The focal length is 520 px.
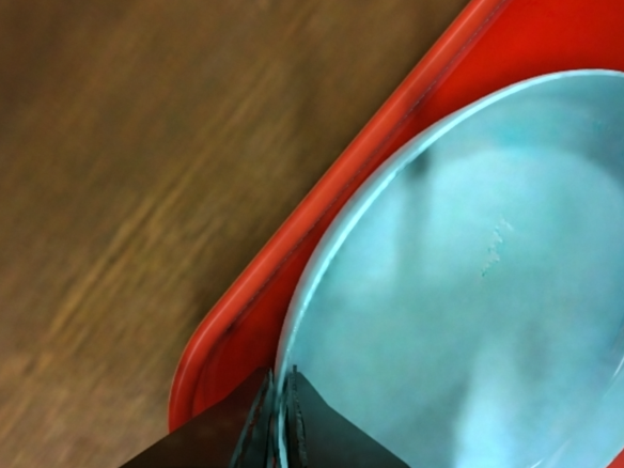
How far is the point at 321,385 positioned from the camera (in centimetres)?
16.9

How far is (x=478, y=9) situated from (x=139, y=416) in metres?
0.145

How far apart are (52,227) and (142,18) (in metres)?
0.054

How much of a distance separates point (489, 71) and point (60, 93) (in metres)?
0.120

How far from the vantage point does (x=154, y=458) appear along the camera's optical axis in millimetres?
88

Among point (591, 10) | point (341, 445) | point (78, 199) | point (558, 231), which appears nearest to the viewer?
point (341, 445)

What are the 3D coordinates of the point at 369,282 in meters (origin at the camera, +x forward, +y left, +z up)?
(0.163, -0.018, -0.015)

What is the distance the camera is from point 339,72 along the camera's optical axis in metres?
0.142

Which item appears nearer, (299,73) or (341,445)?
(341,445)

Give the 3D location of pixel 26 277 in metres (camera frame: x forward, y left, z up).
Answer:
(0.125, 0.071, -0.011)

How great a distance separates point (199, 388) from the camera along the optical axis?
14.3cm

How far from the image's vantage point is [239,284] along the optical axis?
130 millimetres

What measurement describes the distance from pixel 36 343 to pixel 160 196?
0.050m

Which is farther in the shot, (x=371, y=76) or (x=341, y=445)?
(x=371, y=76)

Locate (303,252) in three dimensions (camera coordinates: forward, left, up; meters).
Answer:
(0.153, 0.003, -0.006)

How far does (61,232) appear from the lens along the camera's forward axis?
125 millimetres

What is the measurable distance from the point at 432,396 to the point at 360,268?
67 millimetres

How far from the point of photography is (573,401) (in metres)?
0.235

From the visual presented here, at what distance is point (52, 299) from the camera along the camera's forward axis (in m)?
0.129

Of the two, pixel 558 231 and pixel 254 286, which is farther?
pixel 558 231

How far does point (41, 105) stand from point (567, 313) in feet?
0.650

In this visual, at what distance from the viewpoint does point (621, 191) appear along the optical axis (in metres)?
0.199

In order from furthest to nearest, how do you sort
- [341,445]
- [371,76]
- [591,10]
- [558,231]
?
[558,231], [591,10], [371,76], [341,445]
